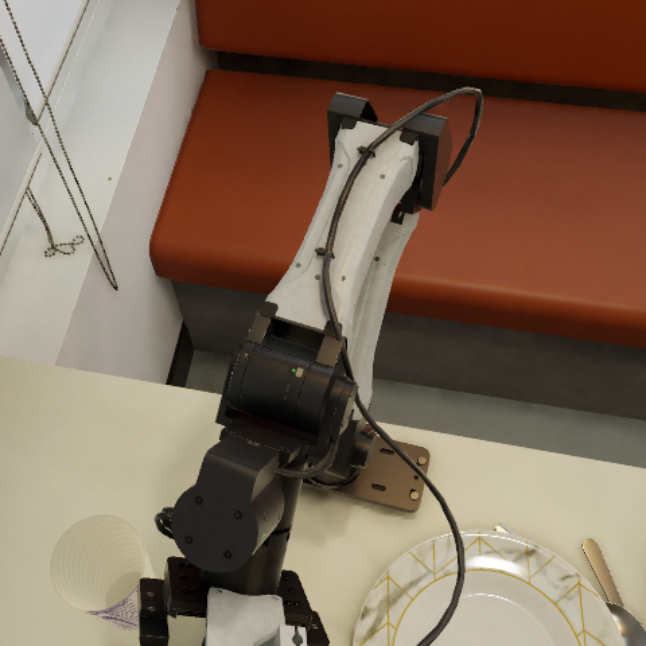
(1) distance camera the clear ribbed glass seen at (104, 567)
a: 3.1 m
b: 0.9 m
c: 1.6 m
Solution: b
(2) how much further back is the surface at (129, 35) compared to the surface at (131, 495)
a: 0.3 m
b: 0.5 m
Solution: b
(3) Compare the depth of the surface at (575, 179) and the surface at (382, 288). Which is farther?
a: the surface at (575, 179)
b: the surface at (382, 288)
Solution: a
